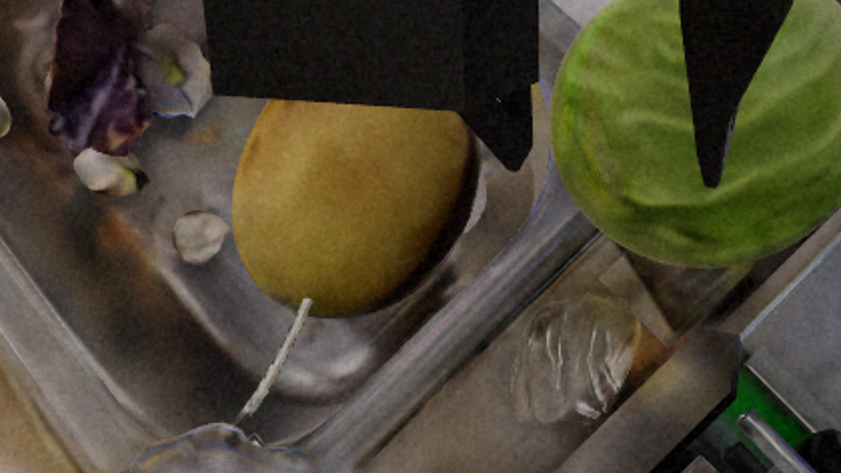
The real-world width of the purple vegetable scraps at (99, 109) is close to 8.3 centimeters.
Side to side, the width of the whitish scrap at (195, 245) is about 4.0 centimeters.
The actual distance between the purple leaf at (109, 31) and the whitish scrap at (195, 245) is close to 20.3 centimeters.
